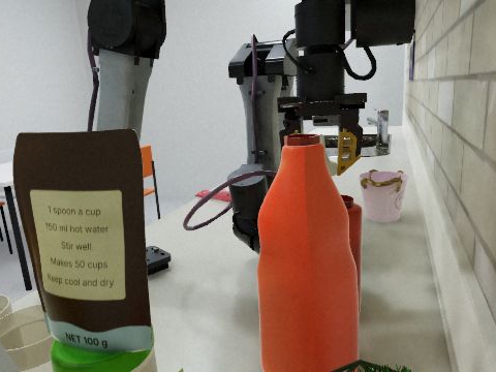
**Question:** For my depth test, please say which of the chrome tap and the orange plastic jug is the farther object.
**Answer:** the chrome tap

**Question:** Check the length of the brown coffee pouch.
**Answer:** 0.176 m

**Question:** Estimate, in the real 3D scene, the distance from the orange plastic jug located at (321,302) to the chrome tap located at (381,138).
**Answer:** 1.642 m

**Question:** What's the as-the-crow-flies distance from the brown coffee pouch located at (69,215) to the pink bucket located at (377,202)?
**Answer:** 0.649 m

